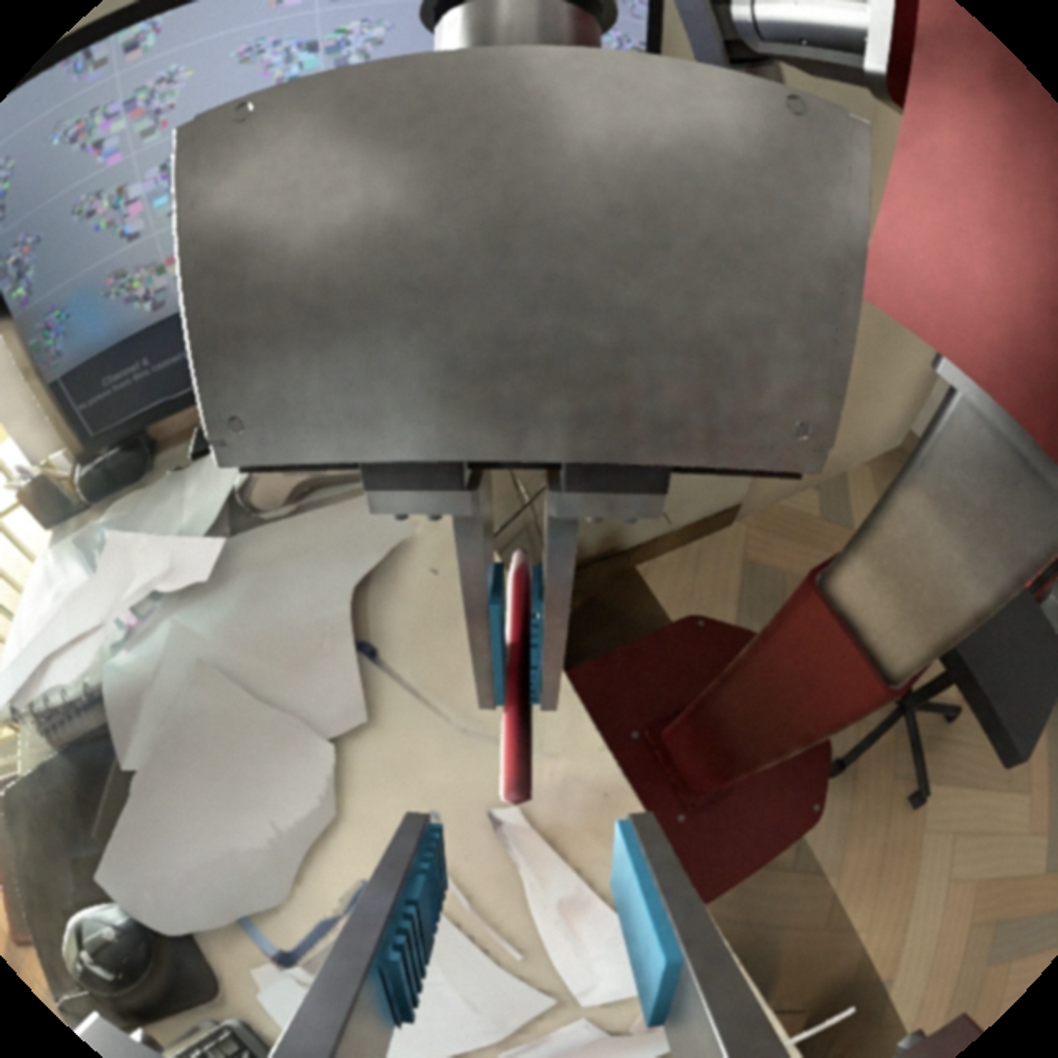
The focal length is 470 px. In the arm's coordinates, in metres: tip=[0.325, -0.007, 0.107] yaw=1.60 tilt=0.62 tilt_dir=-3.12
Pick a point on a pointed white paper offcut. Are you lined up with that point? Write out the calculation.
Pointed white paper offcut: at (572, 948)
Spot straight below the gripper: (528, 849)
Gap right in the picture ≈ 0.026 m
Gap up in the picture ≈ -0.068 m
Picture right, in the arm's axes = (cos(yaw), sin(yaw)) = (cos(1.60), sin(1.60)) = (-0.029, 1.000)
Picture up, in the arm's axes = (-sin(yaw), cos(yaw)) = (-1.000, -0.029)
Move = gap right × picture right + gap up × picture up = 0.026 × (-0.029, 1.000) + (-0.068) × (-1.000, -0.029) = (0.067, 0.028) m
Target = tip + move = (0.325, -0.007) + (0.067, 0.028) = (0.392, 0.021) m
Distance to move = √(0.067² + 0.028²) = 0.073 m
Lined up (within 0.02 m)? 0.073 ≥ 0.02, so no
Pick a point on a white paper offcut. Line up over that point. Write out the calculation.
White paper offcut: at (78, 627)
Spot straight below the gripper: (528, 849)
Gap right in the picture ≈ -0.404 m
Gap up in the picture ≈ 0.106 m
Picture right, in the arm's axes = (cos(yaw), sin(yaw)) = (cos(1.60), sin(1.60)) = (-0.029, 1.000)
Picture up, in the arm's axes = (-sin(yaw), cos(yaw)) = (-1.000, -0.029)
Move = gap right × picture right + gap up × picture up = -0.404 × (-0.029, 1.000) + 0.106 × (-1.000, -0.029) = (-0.094, -0.407) m
Target = tip + move = (0.325, -0.007) + (-0.094, -0.407) = (0.231, -0.414) m
Distance to move = √((-0.094)² + (-0.407)²) = 0.418 m
Lined up before moving (within 0.02 m)? 0.418 ≥ 0.02, so no
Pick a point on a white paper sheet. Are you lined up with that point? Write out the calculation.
White paper sheet: at (187, 829)
Spot straight below the gripper: (528, 849)
Gap right in the picture ≈ -0.234 m
Gap up in the picture ≈ -0.024 m (measured parallel to the ground, though from here the point appears above the landing spot)
Picture right, in the arm's axes = (cos(yaw), sin(yaw)) = (cos(1.60), sin(1.60)) = (-0.029, 1.000)
Picture up, in the arm's axes = (-sin(yaw), cos(yaw)) = (-1.000, -0.029)
Move = gap right × picture right + gap up × picture up = -0.234 × (-0.029, 1.000) + (-0.024) × (-1.000, -0.029) = (0.031, -0.233) m
Target = tip + move = (0.325, -0.007) + (0.031, -0.233) = (0.356, -0.240) m
Distance to move = √(0.031² + (-0.233)²) = 0.235 m
Lined up (within 0.02 m)? 0.235 ≥ 0.02, so no
